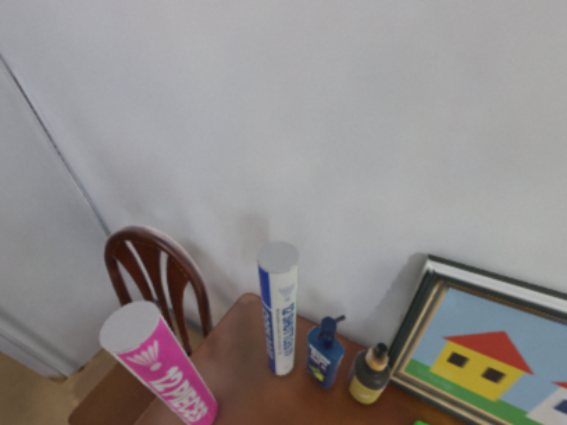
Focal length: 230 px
What's the camera depth reading for the dark wooden chair near [152, 238]?
A. 353 mm
B. 96 mm
C. 184 mm
D. 675 mm
D. 675 mm
200 mm: is the blue pump bottle near [320, 368] farther than that from the camera?
A. No
B. Yes
B. Yes
Camera-to-pixel [104, 254] range?
A. 778 mm
B. 1324 mm
A. 778 mm
which one is more distant the dark pump bottle near [366, 389] or pixel [291, 271]
A. the dark pump bottle near [366, 389]
B. pixel [291, 271]
A. the dark pump bottle near [366, 389]
From this vantage point, how far off is pixel [209, 409]?
A. 452 mm
B. 816 mm
A. 452 mm
Which is closest to the camera between pixel [469, 349] and pixel [167, 313]?
A. pixel [167, 313]
B. pixel [469, 349]
B. pixel [469, 349]
